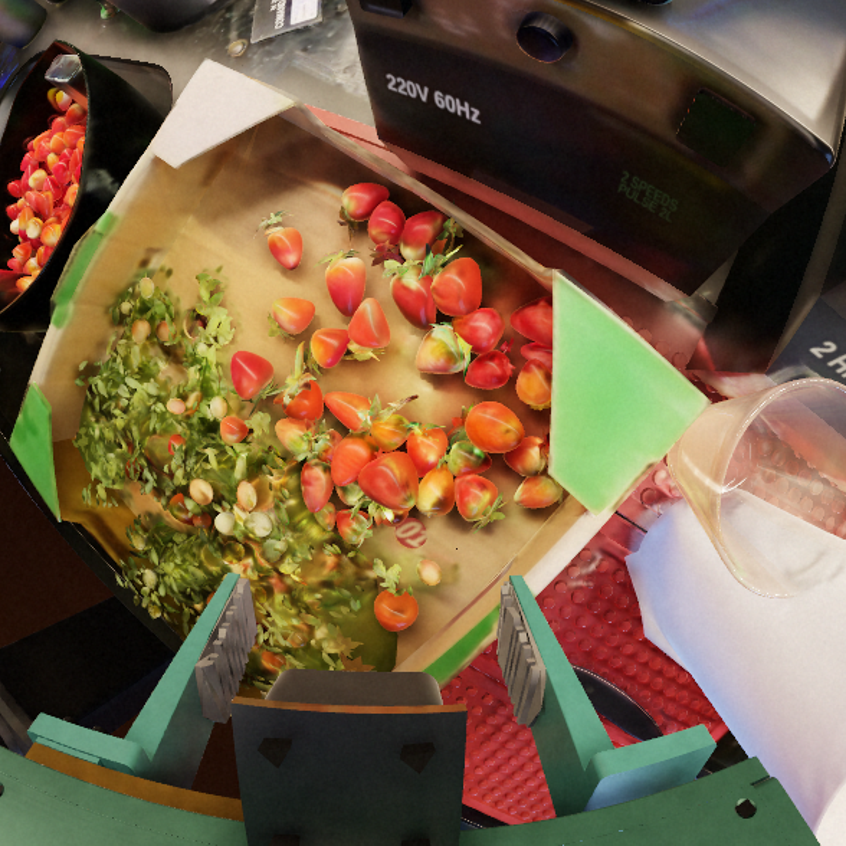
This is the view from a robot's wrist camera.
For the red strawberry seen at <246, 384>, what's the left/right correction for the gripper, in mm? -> 78 mm to the left.
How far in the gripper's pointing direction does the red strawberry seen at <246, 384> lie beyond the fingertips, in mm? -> Approx. 142 mm.
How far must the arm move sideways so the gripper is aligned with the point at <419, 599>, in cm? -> 2.4 cm to the right.
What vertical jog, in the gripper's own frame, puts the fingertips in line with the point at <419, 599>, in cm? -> 8.5 cm down.
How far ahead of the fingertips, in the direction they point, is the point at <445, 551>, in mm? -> Approx. 119 mm.
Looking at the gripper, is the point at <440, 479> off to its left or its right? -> Right.
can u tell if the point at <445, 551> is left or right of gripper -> Right.
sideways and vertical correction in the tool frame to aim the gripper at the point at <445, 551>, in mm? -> 38 mm to the right / 51 mm down.
